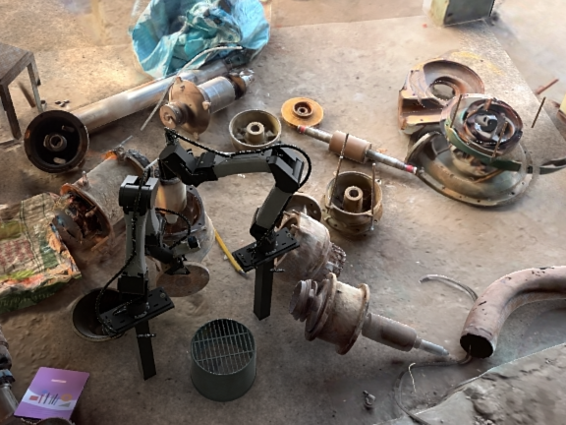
Along the camera's viewing axis, the rusty bent pipe @ (539, 287) is 9 feet out.
The actual distance between the motor casing @ (90, 218) and the surface at (479, 148) is close to 5 feet.
The distance between the lens and the dark round metal flange @ (40, 151) is 10 feet.
The depth of the long metal shaft @ (354, 151) is 10 feet.
From the lens, the surface at (65, 422) is about 7 feet away.
